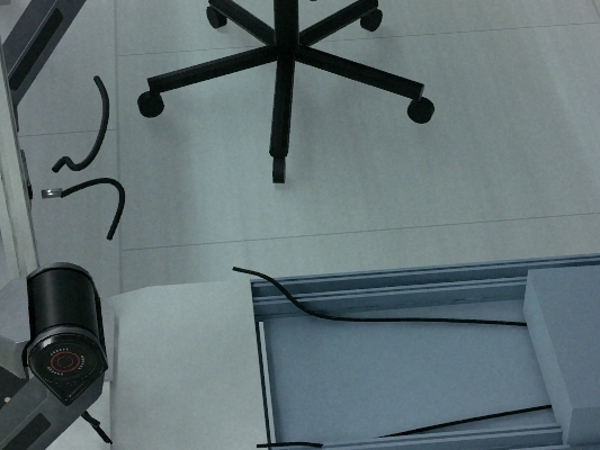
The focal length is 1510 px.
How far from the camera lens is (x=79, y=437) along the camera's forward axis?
5.539 ft

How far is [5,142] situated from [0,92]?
0.200 feet

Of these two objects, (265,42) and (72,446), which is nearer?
(72,446)

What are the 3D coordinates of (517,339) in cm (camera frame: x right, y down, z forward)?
(26.5, 14.0, 184.3)

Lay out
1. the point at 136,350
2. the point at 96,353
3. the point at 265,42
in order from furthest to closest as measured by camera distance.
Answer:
the point at 265,42, the point at 136,350, the point at 96,353

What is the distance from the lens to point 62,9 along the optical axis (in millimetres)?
1819

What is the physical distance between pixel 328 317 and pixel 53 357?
2.140 feet

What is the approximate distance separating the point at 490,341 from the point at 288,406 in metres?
0.266

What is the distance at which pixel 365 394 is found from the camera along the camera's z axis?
5.837 feet

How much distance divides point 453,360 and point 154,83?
1591 millimetres

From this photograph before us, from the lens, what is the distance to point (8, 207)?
5.106 feet

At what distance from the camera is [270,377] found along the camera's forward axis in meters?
1.801

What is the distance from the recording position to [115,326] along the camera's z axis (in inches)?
71.86

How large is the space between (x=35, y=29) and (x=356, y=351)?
0.548 meters

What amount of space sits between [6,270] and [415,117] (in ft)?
5.087

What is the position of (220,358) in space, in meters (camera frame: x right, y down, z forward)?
(-0.094, 0.158, 1.784)

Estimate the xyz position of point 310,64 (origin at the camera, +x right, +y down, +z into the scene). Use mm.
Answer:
(22, -349, 3285)

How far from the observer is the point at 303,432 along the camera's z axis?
68.38 inches

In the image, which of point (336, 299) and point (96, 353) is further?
point (336, 299)

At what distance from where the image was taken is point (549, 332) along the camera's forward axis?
5.718 feet

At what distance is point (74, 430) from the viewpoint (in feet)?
5.563

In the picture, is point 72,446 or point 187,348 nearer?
point 72,446

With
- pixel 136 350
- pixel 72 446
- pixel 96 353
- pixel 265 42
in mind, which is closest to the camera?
pixel 96 353
